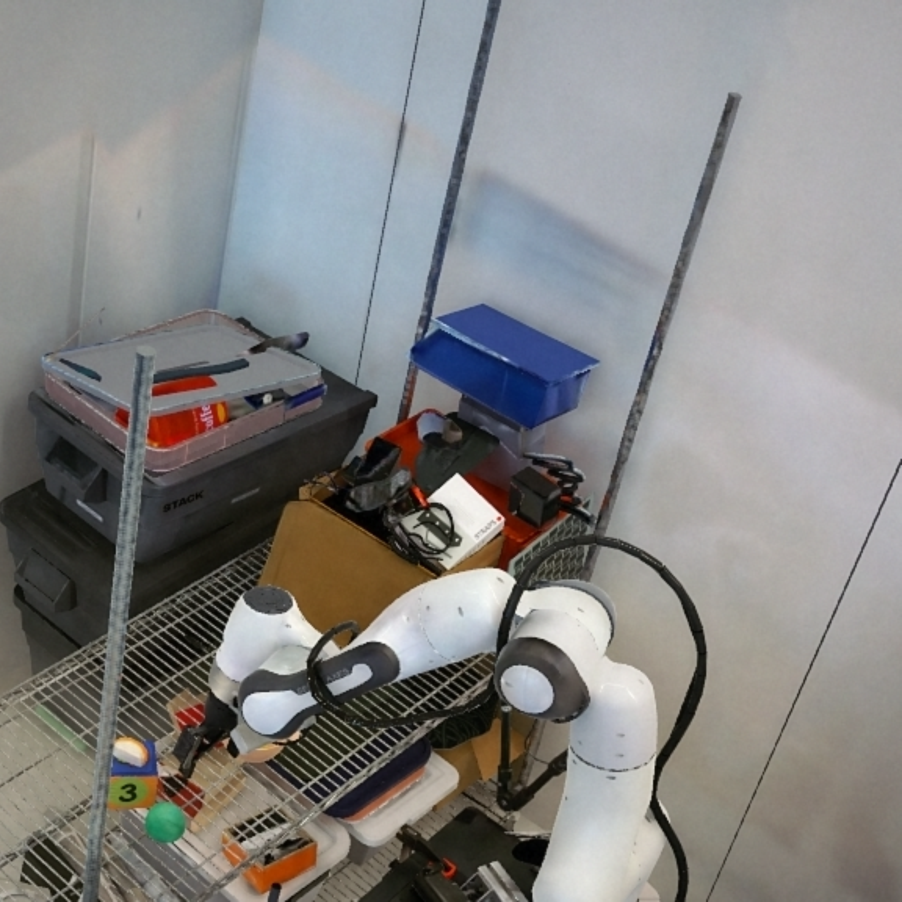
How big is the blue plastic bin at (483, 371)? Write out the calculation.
Physical span: about 31.4 cm
Edge pixels: (430, 328), (577, 402)
Apparent span = sqrt((577 - 430)^2 + (402 - 328)^2) = 165 px
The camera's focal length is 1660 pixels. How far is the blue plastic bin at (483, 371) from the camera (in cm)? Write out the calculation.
Depth = focal length * physical span / apparent span = 1660 * 31.4 / 165 = 315.9 cm
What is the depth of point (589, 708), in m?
2.048
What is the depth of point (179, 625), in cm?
360.7
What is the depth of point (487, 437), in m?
3.227
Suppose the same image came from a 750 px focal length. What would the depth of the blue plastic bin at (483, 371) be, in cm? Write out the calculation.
Depth = focal length * physical span / apparent span = 750 * 31.4 / 165 = 142.7 cm
